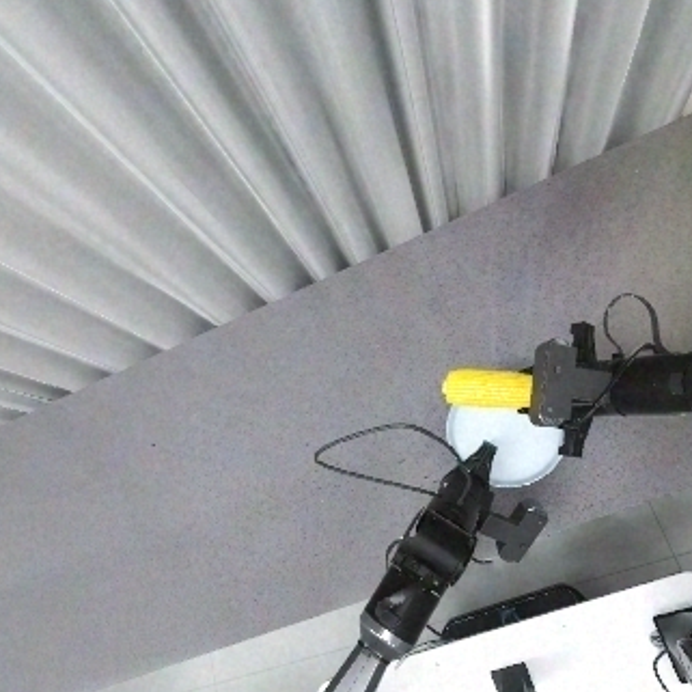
How far from the camera would you say the yellow corn located at (507, 397) is? ~0.496 m.
Work out how far the yellow corn located at (507, 397) is from the point at (326, 419). ~0.361 m.
distance camera the point at (408, 111) ~0.654 m.
What's farther from the viewpoint: the point at (421, 654) or the point at (296, 680)? The point at (296, 680).
What depth does the camera see the point at (326, 419) at? ~0.770 m.
